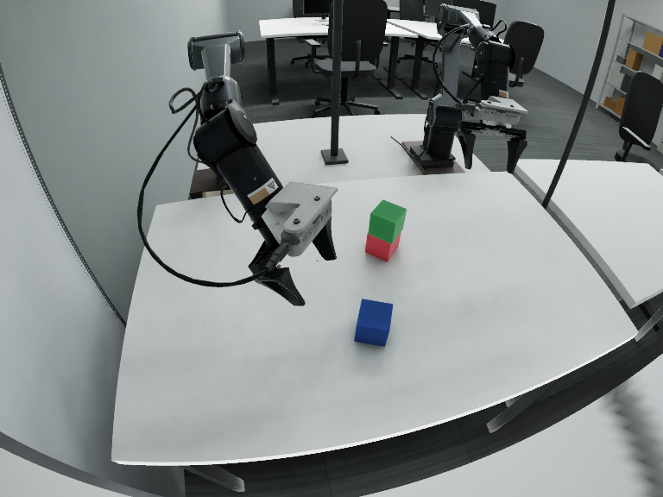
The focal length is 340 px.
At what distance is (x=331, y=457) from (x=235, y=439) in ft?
2.486

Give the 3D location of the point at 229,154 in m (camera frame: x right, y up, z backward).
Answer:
(-0.120, 0.111, -0.379)

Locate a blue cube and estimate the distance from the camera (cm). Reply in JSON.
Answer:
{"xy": [372, 319], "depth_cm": 49.8}

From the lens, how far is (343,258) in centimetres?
65.6

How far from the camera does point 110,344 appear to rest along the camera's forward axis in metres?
0.680

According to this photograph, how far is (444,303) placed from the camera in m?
0.581

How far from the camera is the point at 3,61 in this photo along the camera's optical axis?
37.6 cm

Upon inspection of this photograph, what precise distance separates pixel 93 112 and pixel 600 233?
4.955ft

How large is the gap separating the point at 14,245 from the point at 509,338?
0.851 metres

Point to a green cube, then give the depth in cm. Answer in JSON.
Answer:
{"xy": [387, 229], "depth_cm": 59.9}

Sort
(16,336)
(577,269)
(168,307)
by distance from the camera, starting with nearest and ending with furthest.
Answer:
(16,336)
(168,307)
(577,269)

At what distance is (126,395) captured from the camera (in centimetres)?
43.3

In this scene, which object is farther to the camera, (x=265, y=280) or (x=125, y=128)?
(x=125, y=128)

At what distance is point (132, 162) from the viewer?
113.8 centimetres

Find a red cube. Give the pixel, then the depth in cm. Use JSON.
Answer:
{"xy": [382, 249], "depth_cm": 63.6}

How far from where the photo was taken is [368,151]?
3.429ft

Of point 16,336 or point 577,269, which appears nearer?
point 16,336

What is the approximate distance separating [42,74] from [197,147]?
61.3 centimetres

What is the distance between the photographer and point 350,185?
0.832 meters

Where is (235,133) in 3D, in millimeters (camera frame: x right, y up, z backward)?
(-110, 131, -364)
